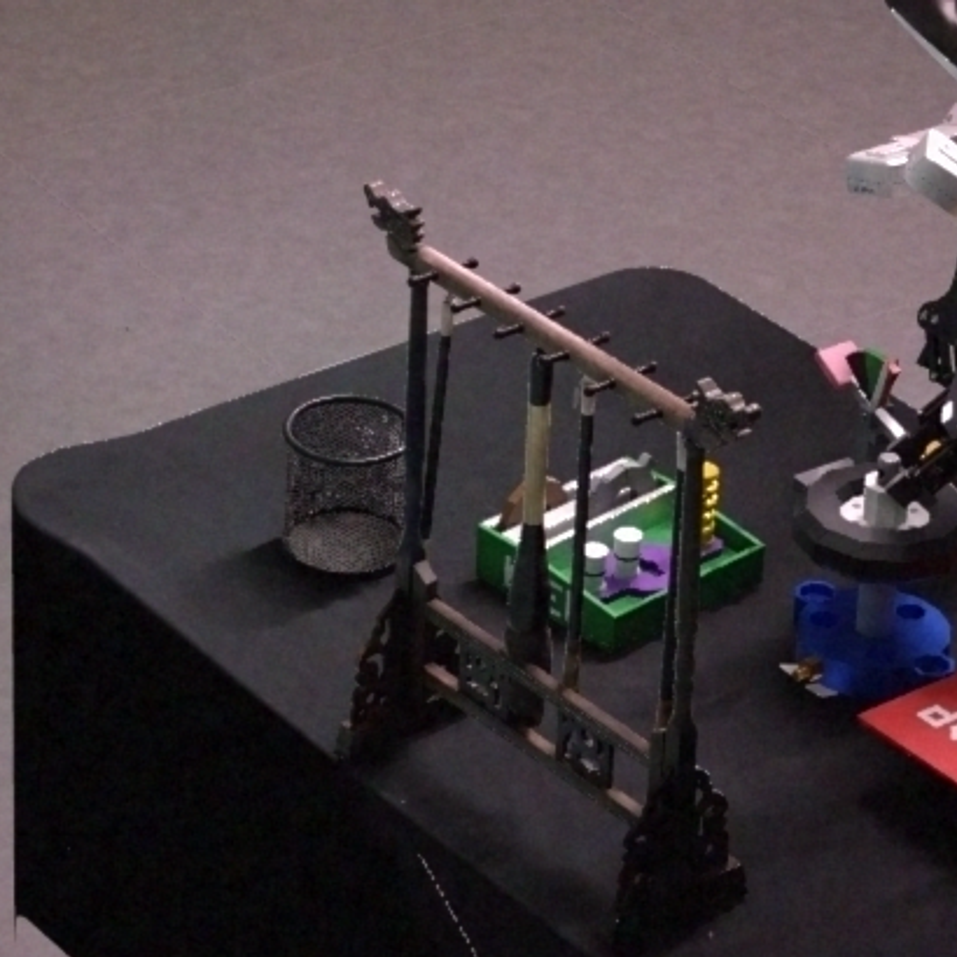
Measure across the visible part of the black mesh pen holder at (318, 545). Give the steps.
Physical size ≈ 12.8 cm
Opposite edges: (344, 395), (344, 582)
Size in pixels = 582 − 395 = 187 px
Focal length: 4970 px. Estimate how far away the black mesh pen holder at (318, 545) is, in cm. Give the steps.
Distance from the camera = focal length × physical size ÷ size in pixels = 4970 × 12.8 ÷ 187 = 340.2 cm
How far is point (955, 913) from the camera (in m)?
2.989
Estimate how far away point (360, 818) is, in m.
3.121
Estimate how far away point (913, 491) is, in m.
3.127
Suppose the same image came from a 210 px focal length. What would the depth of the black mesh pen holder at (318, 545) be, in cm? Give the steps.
Distance from the camera = focal length × physical size ÷ size in pixels = 210 × 12.8 ÷ 187 = 14.4 cm
